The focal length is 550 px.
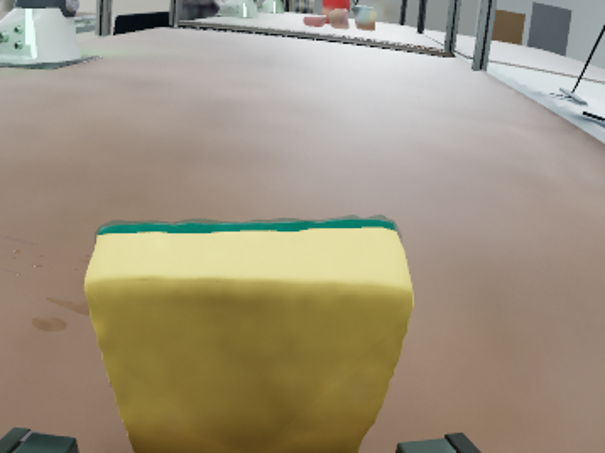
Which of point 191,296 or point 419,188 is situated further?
point 419,188

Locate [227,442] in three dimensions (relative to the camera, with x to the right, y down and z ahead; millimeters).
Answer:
(-17, 51, 122)

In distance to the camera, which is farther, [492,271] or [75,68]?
[75,68]

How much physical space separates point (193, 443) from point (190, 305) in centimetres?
4.1

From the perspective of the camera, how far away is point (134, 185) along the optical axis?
0.414 m

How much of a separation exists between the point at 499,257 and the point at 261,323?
296 millimetres

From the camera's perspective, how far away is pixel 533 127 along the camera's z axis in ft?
2.716

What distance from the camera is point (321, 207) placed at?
416 millimetres

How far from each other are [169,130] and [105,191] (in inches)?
7.53

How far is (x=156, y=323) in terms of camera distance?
10.4 cm

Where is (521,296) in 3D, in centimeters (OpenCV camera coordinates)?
(13.4, 4.4, 31.7)

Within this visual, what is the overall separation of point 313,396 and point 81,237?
25.0cm

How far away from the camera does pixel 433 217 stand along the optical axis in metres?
0.422

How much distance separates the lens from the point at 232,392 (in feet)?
0.377

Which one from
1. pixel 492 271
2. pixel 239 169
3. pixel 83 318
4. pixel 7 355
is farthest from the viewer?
pixel 239 169

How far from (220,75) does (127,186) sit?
591 mm

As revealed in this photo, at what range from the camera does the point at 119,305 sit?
10.1cm

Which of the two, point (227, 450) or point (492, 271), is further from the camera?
point (492, 271)

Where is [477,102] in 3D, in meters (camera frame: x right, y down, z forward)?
(0.335, -0.230, 0.989)

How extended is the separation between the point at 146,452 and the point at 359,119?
64.0cm

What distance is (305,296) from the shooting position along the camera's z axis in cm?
10.5

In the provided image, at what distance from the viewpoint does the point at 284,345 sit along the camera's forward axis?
4.33 inches

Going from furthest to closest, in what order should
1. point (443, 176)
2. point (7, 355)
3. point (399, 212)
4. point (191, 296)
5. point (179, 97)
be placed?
1. point (179, 97)
2. point (443, 176)
3. point (399, 212)
4. point (7, 355)
5. point (191, 296)
